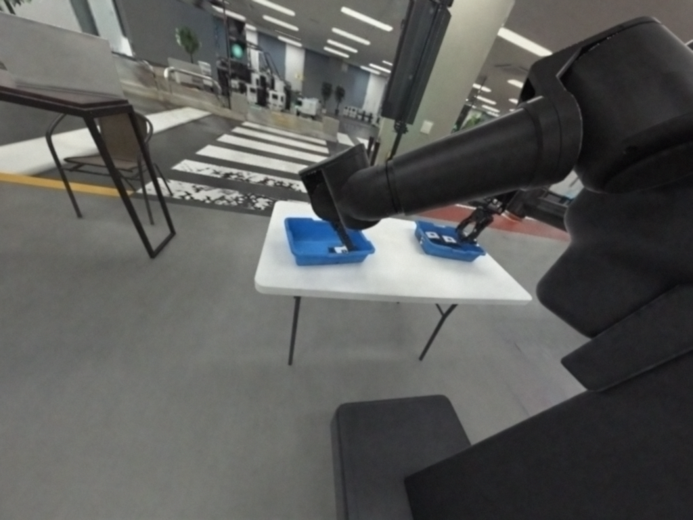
Operator: From where the camera stands, is point (499, 466) or the table @ (31, 95) closer?
Robot: point (499, 466)
Operator: Tell me which of point (428, 373) and point (342, 492) is more distant from the lens.
Robot: point (428, 373)
Operator: How far away from the viewer does point (181, 363) sit in inches?
Robot: roughly 41.6 inches
Operator: Can you see whether point (134, 228) or point (603, 425) is farther from the camera?
Robot: point (134, 228)
Operator: Depth of point (24, 357) from the viewer in inches?
Robot: roughly 36.6 inches
